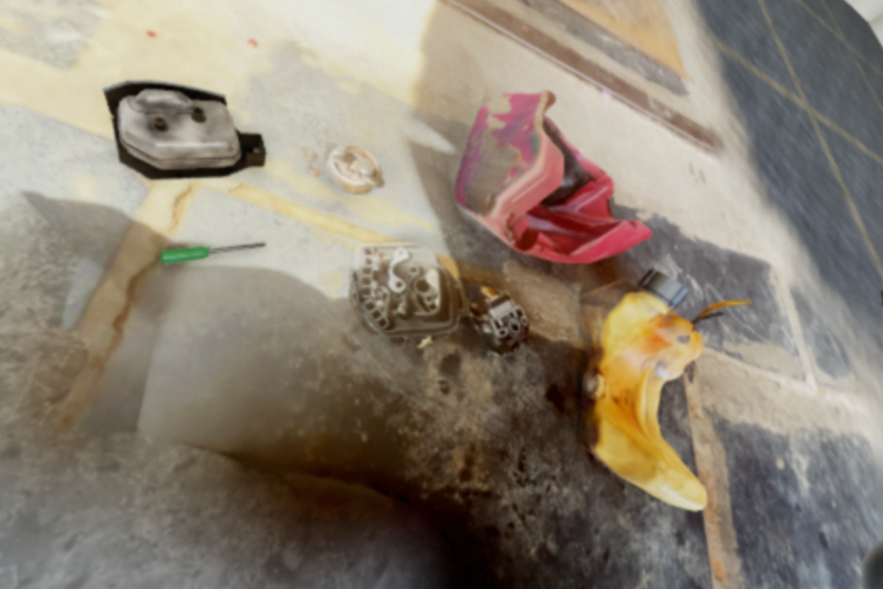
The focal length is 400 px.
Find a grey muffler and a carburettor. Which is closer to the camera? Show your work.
Grey muffler: pixel (131, 113), depth ≈ 32.6 cm
Carburettor: pixel (502, 331), depth ≈ 42.9 cm
Comparison: 32.6 < 42.9
Closer: grey muffler
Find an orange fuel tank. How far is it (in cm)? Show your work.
Position in the image: (620, 312)
Endpoints: (626, 479), (664, 303)
Span in the image = √((664 − 626)² + (479 − 303)²) = 180 px
True span ≈ 18.9 cm
Depth = focal length × true span ÷ span in the image = 400 × 18.9 ÷ 180 = 42.0 cm
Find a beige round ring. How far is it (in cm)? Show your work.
Position in the image: (348, 168)
Endpoints: (329, 159), (375, 182)
Span in the image = √((375 − 329)² + (182 − 159)²) = 51 px
True span ≈ 5.4 cm
Depth = focal length × true span ÷ span in the image = 400 × 5.4 ÷ 51 = 42.4 cm
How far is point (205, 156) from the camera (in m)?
0.355
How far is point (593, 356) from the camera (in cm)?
50.4
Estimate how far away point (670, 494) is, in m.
0.381
